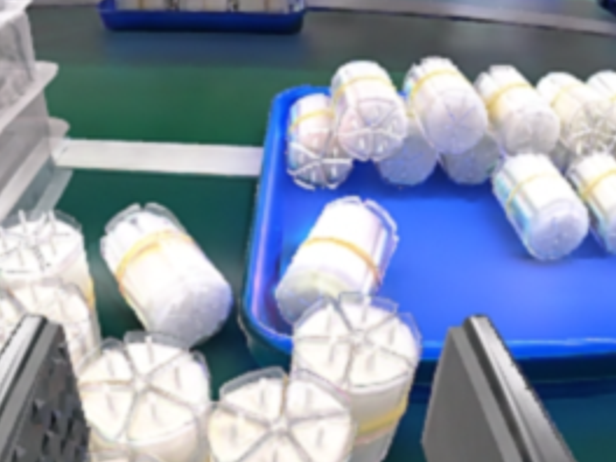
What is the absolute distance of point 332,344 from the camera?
0.167 m

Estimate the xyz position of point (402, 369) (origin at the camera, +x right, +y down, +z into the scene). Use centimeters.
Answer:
(2.8, 4.2, 17.0)

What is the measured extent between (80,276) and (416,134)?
20.9cm

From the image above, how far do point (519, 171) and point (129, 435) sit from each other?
9.94 inches

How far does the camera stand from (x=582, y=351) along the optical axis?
0.213 metres

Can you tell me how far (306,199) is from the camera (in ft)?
1.109

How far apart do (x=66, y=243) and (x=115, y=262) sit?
3.8 centimetres

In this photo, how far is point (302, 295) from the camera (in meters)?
0.235

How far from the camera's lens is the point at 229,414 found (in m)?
0.153

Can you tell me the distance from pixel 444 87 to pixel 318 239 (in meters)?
0.127

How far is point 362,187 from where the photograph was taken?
0.353 meters

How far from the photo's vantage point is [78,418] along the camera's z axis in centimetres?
7.9

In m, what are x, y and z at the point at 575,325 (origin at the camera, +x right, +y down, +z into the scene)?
(0.130, 0.049, 0.262)

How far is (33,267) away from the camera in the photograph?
0.192m

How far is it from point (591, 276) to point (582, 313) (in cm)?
3.4

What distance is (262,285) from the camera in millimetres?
267

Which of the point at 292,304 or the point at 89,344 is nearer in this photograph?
the point at 89,344

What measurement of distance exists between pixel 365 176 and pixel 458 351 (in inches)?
11.59

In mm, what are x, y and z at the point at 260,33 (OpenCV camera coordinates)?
(-51, -213, 602)
